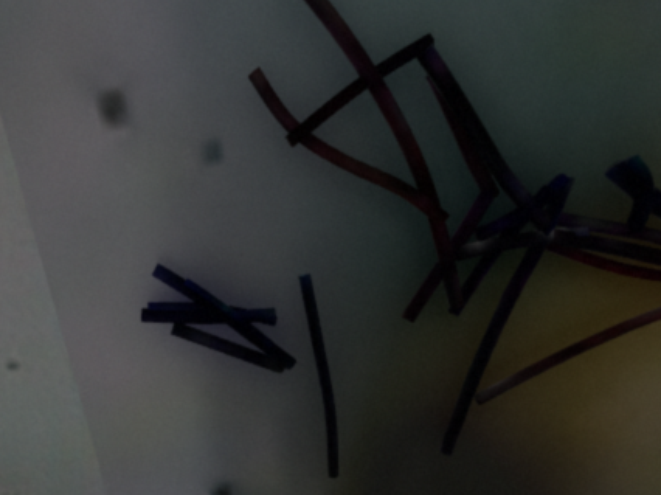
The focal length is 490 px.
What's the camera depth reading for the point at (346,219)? The estimated depth of the point at (346,219) from the camera is 8.7 centimeters.
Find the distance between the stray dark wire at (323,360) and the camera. The camera sees the stray dark wire at (323,360) at a depth of 8.5 centimeters.
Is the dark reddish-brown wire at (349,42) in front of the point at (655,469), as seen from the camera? Yes
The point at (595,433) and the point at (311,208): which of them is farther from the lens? Given the point at (595,433) and the point at (311,208), the farther one from the lens is the point at (595,433).
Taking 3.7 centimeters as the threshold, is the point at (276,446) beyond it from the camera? Yes
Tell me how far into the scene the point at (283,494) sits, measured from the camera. The point at (283,494) appears at a camera distance of 8.8 centimeters.
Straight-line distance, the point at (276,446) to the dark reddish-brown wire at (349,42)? The distance of the point at (276,446) from the dark reddish-brown wire at (349,42) is about 6.5 centimeters.
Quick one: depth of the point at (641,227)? Relative to the camera, the point at (641,227) sits at a depth of 9.6 centimeters.
